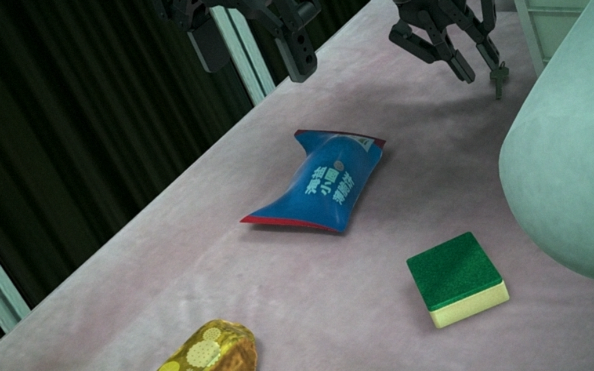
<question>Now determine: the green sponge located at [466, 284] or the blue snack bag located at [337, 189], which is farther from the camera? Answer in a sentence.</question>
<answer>The blue snack bag is deeper.</answer>
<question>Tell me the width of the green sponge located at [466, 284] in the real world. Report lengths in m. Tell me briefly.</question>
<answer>Around 0.069 m, I'd say.</answer>
